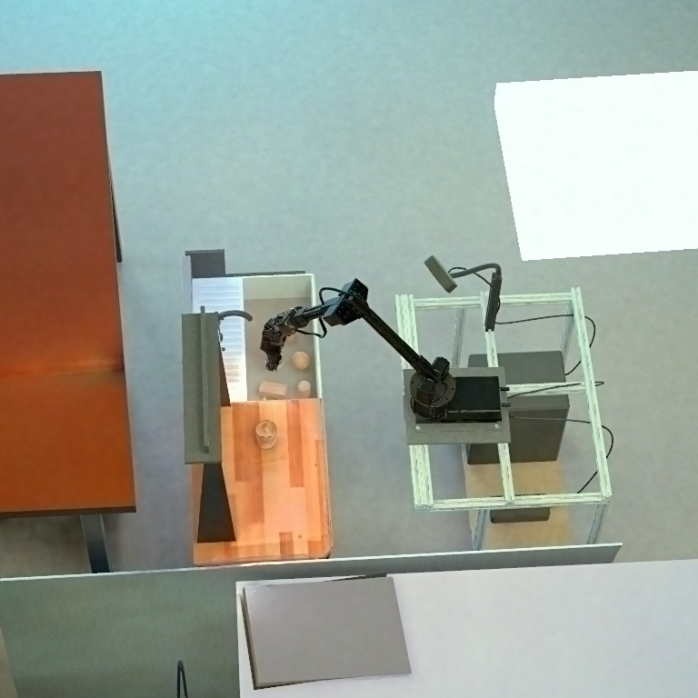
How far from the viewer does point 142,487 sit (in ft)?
15.718

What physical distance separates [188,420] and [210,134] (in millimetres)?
1707

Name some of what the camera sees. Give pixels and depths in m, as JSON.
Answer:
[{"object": "wooden goblet cup", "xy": [269, 427], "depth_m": 4.222}, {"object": "laptop", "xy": [346, 616], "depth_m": 3.837}]

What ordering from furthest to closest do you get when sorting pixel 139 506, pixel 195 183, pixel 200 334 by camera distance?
pixel 195 183
pixel 139 506
pixel 200 334

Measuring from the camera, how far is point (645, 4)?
568.4 cm

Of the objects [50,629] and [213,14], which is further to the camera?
[213,14]

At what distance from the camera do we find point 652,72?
554.6 centimetres

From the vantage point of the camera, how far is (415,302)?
14.473ft

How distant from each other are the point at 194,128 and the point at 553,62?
1.058m

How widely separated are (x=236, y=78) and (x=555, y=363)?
151.6 cm

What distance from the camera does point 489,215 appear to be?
17.258 ft

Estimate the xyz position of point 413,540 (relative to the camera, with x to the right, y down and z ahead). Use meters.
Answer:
(0.160, 0.470, 4.729)

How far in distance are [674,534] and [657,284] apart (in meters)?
0.749

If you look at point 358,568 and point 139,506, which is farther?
point 139,506

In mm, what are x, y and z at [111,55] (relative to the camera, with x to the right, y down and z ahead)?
(-684, -844, 5536)

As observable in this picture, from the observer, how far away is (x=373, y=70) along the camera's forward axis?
552.8 cm

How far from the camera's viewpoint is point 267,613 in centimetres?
383.6

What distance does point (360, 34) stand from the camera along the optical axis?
559.8 cm
